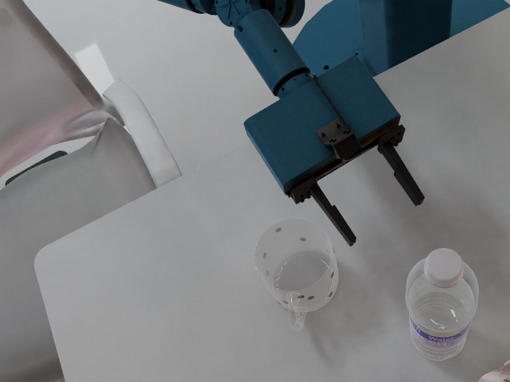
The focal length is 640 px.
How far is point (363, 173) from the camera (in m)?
0.84
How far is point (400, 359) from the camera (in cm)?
72.6
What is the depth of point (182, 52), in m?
2.02
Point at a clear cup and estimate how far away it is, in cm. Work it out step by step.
Pixel: (286, 245)
Edge pixels: (273, 224), (324, 305)
Size in the image = √((324 - 273)² + (305 - 224)²) = 96 px
Actual size ≈ 11.4 cm
Distance = focal length × actual size / size in the image = 640 × 11.4 / 96 = 76.0 cm
